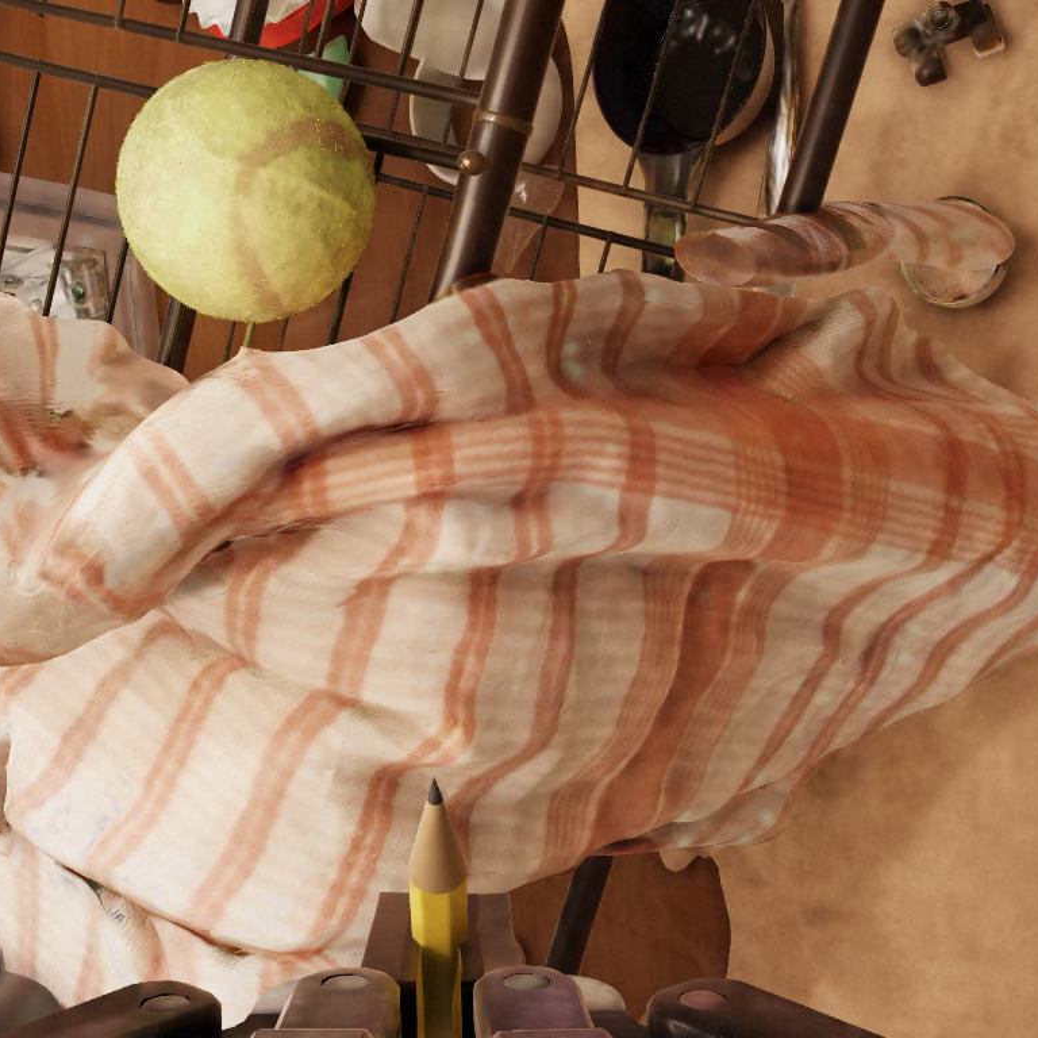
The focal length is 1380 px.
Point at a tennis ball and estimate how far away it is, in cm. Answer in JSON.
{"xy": [262, 153], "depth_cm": 31.9}
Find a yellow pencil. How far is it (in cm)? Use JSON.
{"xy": [446, 894], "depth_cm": 16.3}
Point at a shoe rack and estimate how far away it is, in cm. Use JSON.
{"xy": [499, 96], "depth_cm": 33.1}
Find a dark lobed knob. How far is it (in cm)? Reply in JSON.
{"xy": [927, 43], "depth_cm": 57.8}
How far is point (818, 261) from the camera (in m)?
0.442
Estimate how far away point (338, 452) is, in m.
0.319
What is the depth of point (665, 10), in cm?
64.7
